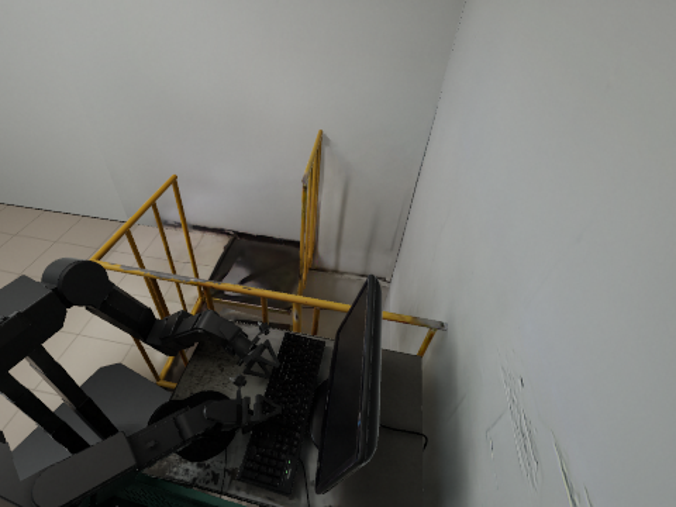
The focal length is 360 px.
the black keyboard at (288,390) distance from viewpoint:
1041 millimeters
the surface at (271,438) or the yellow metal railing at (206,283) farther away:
the yellow metal railing at (206,283)
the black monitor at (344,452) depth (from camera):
721 millimeters
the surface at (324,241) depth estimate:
2620 millimeters
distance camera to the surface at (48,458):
1329 millimeters
